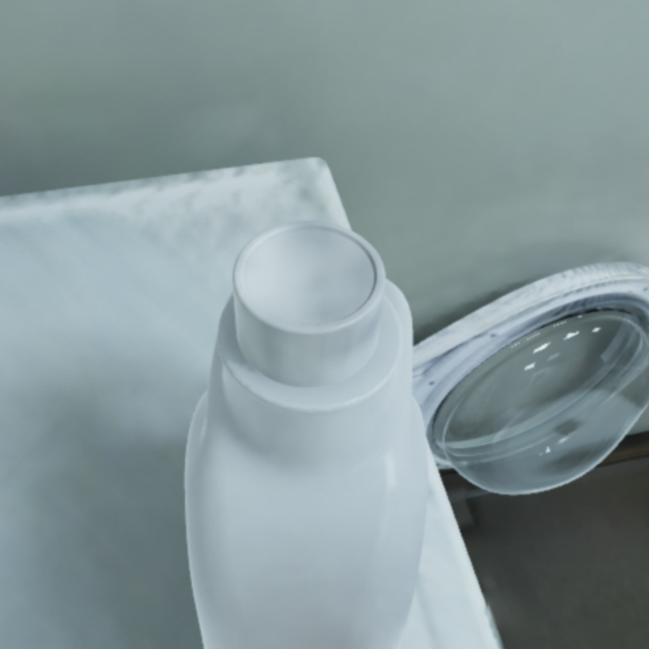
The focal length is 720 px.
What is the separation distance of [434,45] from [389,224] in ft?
0.859

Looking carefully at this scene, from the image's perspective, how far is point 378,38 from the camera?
2.518 feet

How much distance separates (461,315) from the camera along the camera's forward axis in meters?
1.199

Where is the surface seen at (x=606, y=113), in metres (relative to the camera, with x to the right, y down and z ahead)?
(0.356, -0.270, 0.941)

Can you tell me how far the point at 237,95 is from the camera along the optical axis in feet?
2.533

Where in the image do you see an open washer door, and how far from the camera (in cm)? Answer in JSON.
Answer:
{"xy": [579, 365], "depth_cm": 107.9}

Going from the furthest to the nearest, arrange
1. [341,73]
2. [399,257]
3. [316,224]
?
[399,257] > [341,73] > [316,224]

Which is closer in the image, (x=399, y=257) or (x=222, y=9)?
(x=222, y=9)

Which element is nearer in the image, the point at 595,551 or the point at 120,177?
the point at 120,177

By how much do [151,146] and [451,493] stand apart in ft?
3.983

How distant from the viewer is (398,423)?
25.4 cm

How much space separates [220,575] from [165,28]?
0.592 m

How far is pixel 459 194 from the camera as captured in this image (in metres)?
0.983

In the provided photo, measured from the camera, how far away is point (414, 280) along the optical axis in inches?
43.24

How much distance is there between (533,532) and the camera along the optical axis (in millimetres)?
1703

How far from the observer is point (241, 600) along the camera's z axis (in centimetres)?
25.5

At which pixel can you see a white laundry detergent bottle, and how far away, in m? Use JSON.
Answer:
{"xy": [340, 506], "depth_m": 0.249}

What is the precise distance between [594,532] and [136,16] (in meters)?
1.507

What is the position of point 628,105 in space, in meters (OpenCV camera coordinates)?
(0.384, -0.280, 0.941)
